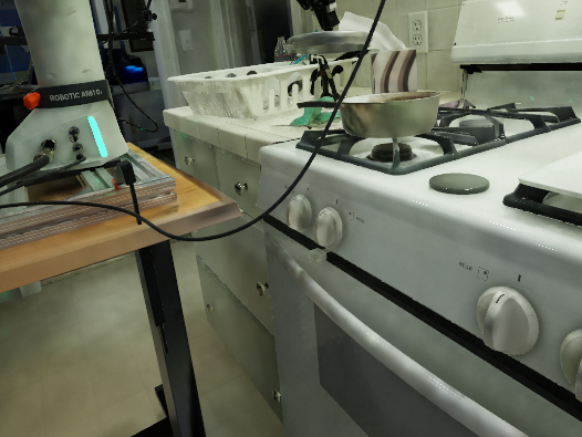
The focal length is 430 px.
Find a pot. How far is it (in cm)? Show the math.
Pixel: (376, 116)
Opposite edges: (339, 115), (436, 115)
Span in the image = 436 − 339 = 97 px
Physical span ≈ 14.7 cm
Distance = focal length × physical span ÷ span in the image = 430 × 14.7 ÷ 97 = 65.2 cm
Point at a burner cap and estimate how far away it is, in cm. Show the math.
Pixel: (476, 183)
Opposite edges: (428, 183), (489, 183)
Span in the image = 489 − 428 = 61 px
Physical span ≈ 6.6 cm
Distance = focal length × physical span ÷ span in the image = 430 × 6.6 ÷ 61 = 46.5 cm
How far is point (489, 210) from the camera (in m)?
0.424
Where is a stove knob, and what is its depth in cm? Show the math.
Pixel: (515, 326)
Opposite edges: (507, 287), (507, 354)
Span in the image = 354 − 287 = 67 px
Physical span ≈ 5.5 cm
Distance = focal length × physical span ÷ span in the image = 430 × 5.5 ÷ 67 = 35.3 cm
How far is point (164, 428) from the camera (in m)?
1.183
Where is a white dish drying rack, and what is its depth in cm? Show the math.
Pixel: (204, 94)
Opposite edges: (187, 102), (320, 84)
Span in the image = √((320 − 187)² + (102 − 84)²) = 134 px
Physical span ≈ 37.3 cm
Distance = focal length × physical span ÷ span in the image = 430 × 37.3 ÷ 134 = 119.7 cm
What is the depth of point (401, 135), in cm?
63.6
